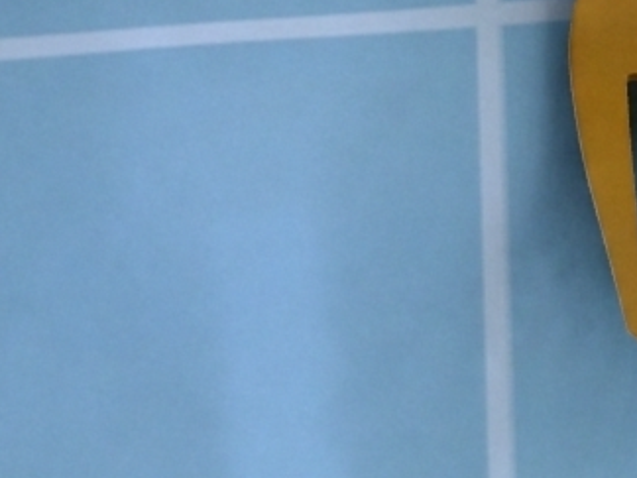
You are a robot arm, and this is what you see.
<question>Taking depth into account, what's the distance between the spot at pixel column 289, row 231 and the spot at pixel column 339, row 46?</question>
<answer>~23 mm</answer>
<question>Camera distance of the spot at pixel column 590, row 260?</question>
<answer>~152 mm</answer>
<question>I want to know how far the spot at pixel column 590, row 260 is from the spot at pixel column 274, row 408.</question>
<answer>~41 mm</answer>
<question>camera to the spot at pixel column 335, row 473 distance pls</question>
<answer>~152 mm</answer>
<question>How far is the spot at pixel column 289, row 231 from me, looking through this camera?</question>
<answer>~156 mm</answer>
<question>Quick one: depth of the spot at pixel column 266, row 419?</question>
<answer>~153 mm</answer>
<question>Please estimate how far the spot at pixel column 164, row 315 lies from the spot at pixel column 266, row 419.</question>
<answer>~18 mm</answer>
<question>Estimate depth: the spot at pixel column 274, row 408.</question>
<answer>~153 mm</answer>
